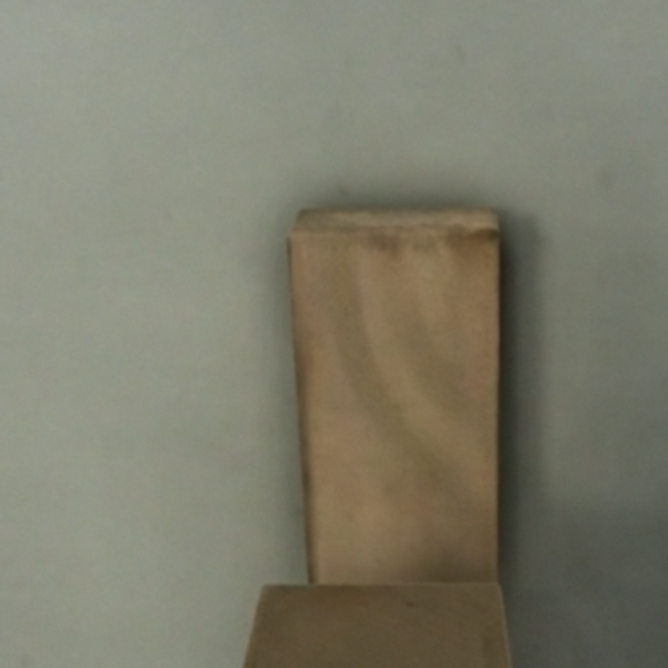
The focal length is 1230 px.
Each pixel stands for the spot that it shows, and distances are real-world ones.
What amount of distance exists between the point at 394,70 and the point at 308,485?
0.208 feet

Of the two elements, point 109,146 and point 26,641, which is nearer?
point 109,146

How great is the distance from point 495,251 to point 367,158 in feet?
0.09

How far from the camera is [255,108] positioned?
0.19 m

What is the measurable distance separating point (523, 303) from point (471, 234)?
2.3cm

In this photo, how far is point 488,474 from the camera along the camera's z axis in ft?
0.61

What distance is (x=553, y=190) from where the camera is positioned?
0.18m

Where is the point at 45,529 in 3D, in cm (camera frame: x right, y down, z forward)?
(-4.9, 3.4, 21.3)

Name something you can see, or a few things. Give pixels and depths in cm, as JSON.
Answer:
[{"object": "long light wooden block", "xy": [364, 322], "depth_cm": 17.9}]

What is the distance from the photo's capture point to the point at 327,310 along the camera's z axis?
179mm

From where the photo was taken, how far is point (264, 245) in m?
0.19

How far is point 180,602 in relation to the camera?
21.5cm

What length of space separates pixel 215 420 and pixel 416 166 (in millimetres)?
53

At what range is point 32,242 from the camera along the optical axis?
7.71 inches

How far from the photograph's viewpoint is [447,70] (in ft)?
0.59

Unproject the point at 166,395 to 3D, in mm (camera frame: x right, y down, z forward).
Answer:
(-27, 10, 202)

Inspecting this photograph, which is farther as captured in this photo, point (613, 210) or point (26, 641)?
point (26, 641)
